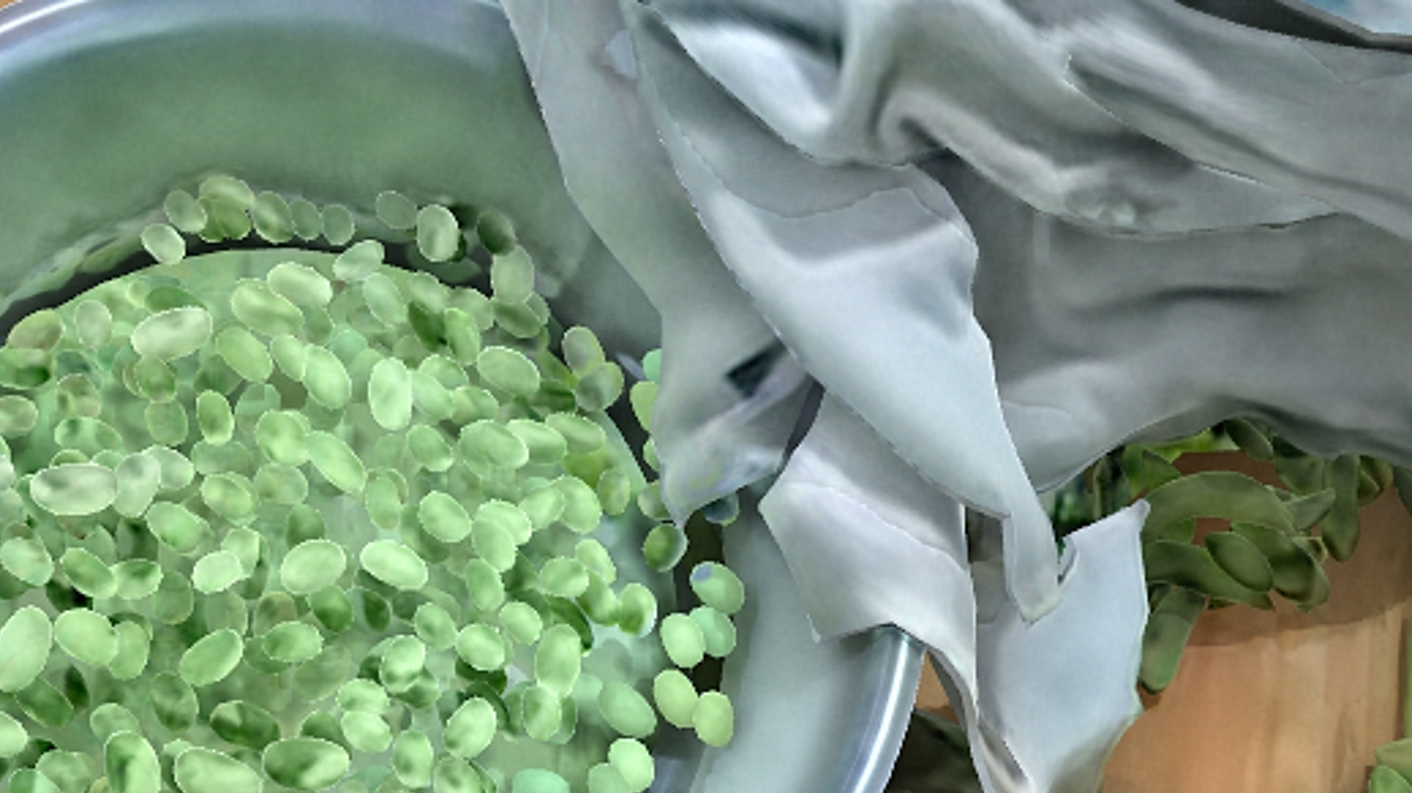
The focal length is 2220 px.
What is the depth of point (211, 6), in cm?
47.1
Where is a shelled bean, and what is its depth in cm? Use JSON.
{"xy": [306, 761], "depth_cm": 41.9}
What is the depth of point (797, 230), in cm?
43.1
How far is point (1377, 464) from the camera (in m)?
0.55
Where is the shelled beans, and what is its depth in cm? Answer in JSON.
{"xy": [464, 688], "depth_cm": 45.9}
